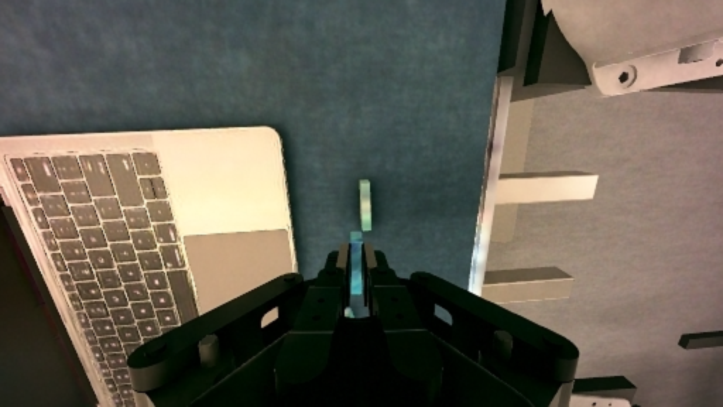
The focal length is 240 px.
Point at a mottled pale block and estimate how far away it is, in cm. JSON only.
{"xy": [363, 209], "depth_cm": 20.6}
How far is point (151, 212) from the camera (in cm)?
19.5
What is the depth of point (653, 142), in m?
1.02
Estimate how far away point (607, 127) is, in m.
0.99
